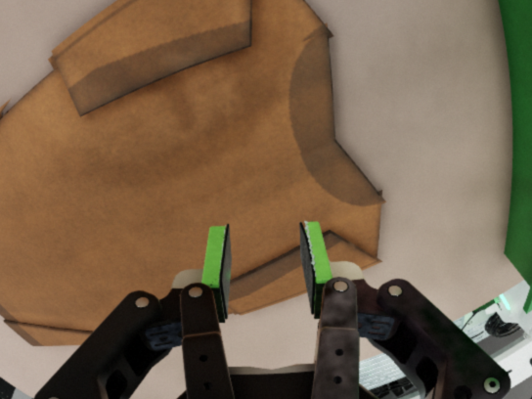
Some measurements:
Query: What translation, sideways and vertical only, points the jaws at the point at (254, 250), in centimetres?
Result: Jog 0.5 centimeters left and 6.1 centimeters down.
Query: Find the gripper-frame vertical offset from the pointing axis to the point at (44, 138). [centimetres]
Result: Go 3.3 centimeters up.
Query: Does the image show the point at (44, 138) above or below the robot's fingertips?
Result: The point at (44, 138) appears above the robot's fingertips in the image.
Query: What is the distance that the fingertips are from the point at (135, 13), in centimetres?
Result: About 13.6 centimeters.
